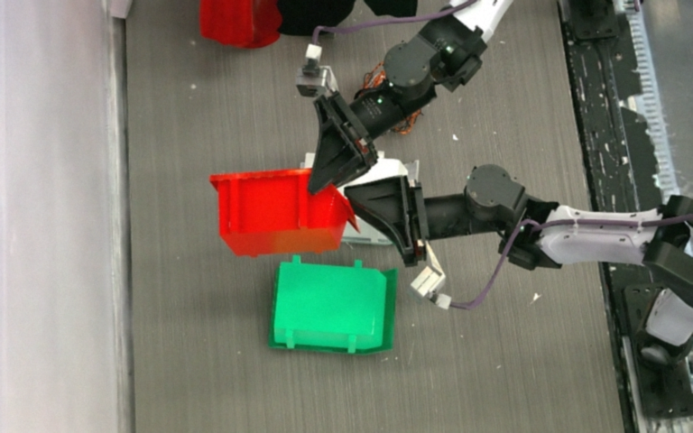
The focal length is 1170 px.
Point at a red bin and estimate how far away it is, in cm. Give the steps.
Location: (273, 226)
Opposite edges: (219, 217), (351, 207)
Span in the image = √((351 − 219)² + (217 − 207)²) = 132 px
Physical span ≈ 17.1 cm
Distance from the camera = focal length × physical span / span in the image = 1170 × 17.1 / 132 = 151.6 cm
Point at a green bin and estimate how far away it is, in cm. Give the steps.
Location: (358, 327)
Opposite edges: (272, 300), (395, 310)
Span in the image = √((395 − 272)² + (310 − 300)²) = 123 px
Physical span ≈ 18.6 cm
Distance from the camera = focal length × physical span / span in the image = 1170 × 18.6 / 123 = 176.9 cm
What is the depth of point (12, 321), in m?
1.159
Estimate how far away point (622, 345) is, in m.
1.729
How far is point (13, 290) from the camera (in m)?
1.174
